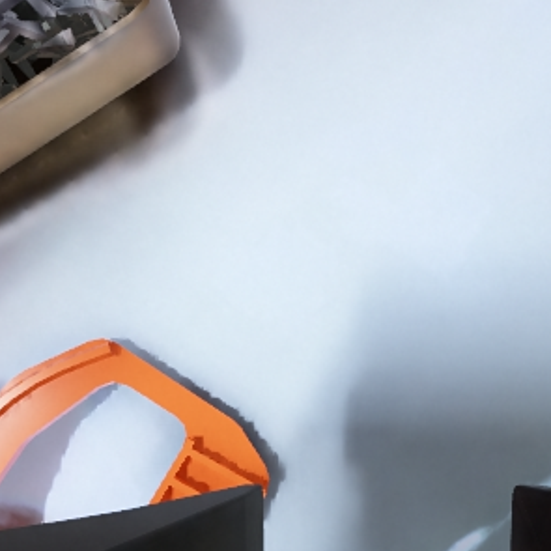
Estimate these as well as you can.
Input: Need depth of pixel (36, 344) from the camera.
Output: 111 mm
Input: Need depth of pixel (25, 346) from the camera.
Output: 111 mm
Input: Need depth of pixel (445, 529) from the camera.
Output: 108 mm
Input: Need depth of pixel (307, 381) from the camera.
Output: 108 mm
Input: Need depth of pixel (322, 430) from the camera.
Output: 108 mm
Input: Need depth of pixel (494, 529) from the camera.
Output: 107 mm
